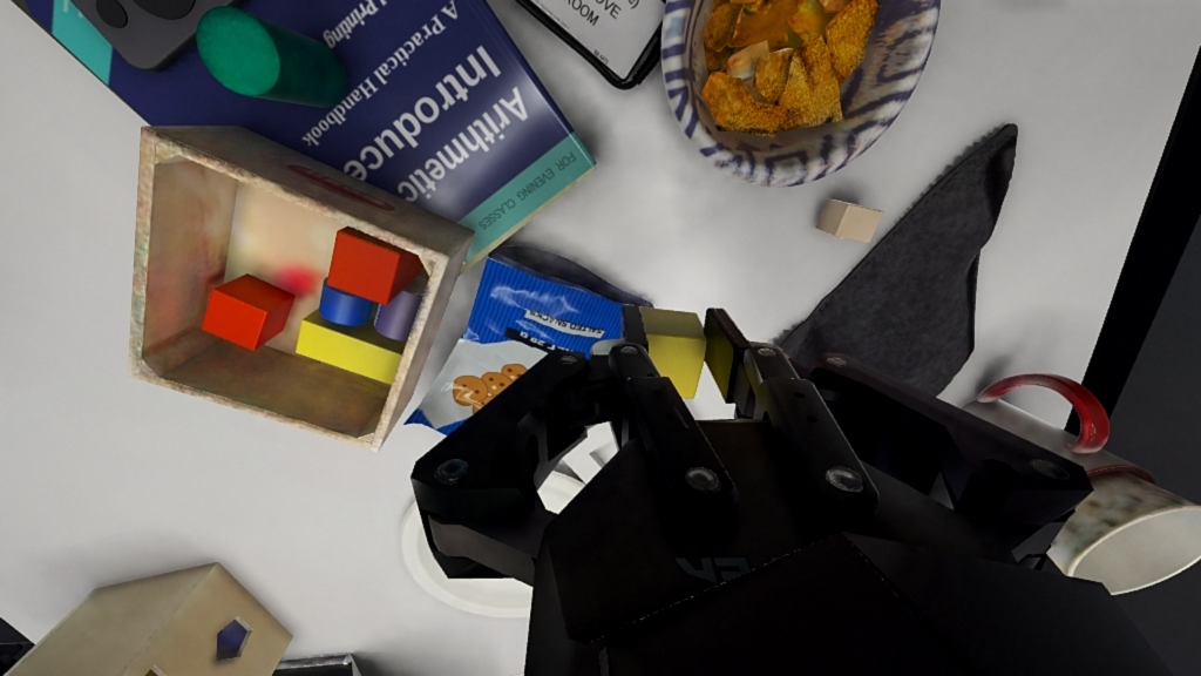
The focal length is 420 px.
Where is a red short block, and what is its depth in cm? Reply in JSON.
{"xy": [245, 310], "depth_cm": 23.7}
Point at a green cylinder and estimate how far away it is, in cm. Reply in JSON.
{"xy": [277, 74], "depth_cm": 17.1}
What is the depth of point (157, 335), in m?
0.22
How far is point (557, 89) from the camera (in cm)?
26.6
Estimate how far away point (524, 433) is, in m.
0.10
